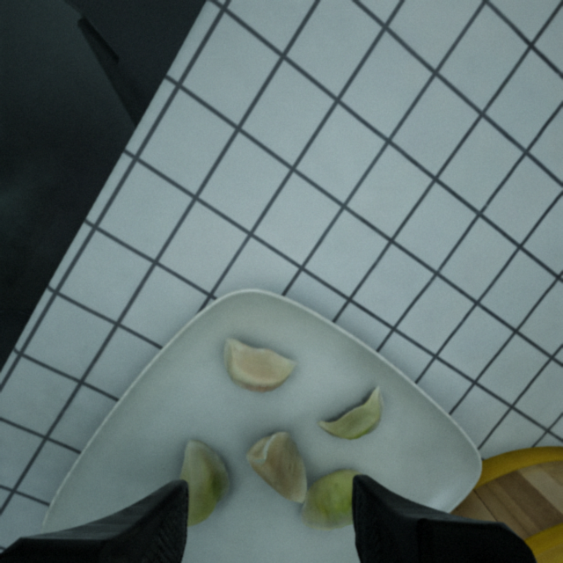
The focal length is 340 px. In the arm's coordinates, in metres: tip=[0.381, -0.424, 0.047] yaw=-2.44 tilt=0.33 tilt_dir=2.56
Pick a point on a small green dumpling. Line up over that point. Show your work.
Small green dumpling: pixel (359, 420)
Spot straight below the gripper: (262, 391)
Offset right in the image ≈ 0.063 m
Offset up in the image ≈ -0.018 m
Image right, in the arm's axes = (cos(yaw), sin(yaw)) = (cos(-2.44), sin(-2.44)) = (-0.764, -0.645)
Image up, in the arm's axes = (-sin(yaw), cos(yaw)) = (0.645, -0.764)
Move = offset right · image right + offset up · image up = 0.063 · (-0.764, -0.645) + (-0.018) · (0.645, -0.764) = (-0.060, -0.027) m
Target = tip + move = (0.381, -0.424) + (-0.060, -0.027) = (0.321, -0.451) m
Length of the move = √((-0.060)² + (-0.027)²) = 0.066 m
Already lined up (within 0.02 m)? 0.066 ≥ 0.02, so no
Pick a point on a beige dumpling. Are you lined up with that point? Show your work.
Beige dumpling: pixel (290, 477)
Spot straight below the gripper: (262, 391)
Offset right in the image ≈ 0.017 m
Offset up in the image ≈ -0.054 m
Image right, in the arm's axes = (cos(yaw), sin(yaw)) = (cos(-2.44), sin(-2.44)) = (-0.764, -0.645)
Image up, in the arm's axes = (-sin(yaw), cos(yaw)) = (0.645, -0.764)
Move = offset right · image right + offset up · image up = 0.017 · (-0.764, -0.645) + (-0.054) · (0.645, -0.764) = (-0.048, 0.030) m
Target = tip + move = (0.381, -0.424) + (-0.048, 0.030) = (0.333, -0.394) m
Length of the move = √((-0.048)² + 0.030²) = 0.057 m
Lined up (within 0.02 m)? 0.057 ≥ 0.02, so no
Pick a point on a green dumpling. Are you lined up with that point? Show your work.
Green dumpling: pixel (202, 486)
Spot straight below the gripper: (262, 391)
Offset right in the image ≈ -0.039 m
Offset up in the image ≈ -0.052 m
Image right, in the arm's axes = (cos(yaw), sin(yaw)) = (cos(-2.44), sin(-2.44)) = (-0.764, -0.645)
Image up, in the arm's axes = (-sin(yaw), cos(yaw)) = (0.645, -0.764)
Move = offset right · image right + offset up · image up = -0.039 · (-0.764, -0.645) + (-0.052) · (0.645, -0.764) = (-0.004, 0.065) m
Target = tip + move = (0.381, -0.424) + (-0.004, 0.065) = (0.377, -0.359) m
Length of the move = √((-0.004)² + 0.065²) = 0.065 m
Lined up (within 0.02 m)? 0.065 ≥ 0.02, so no
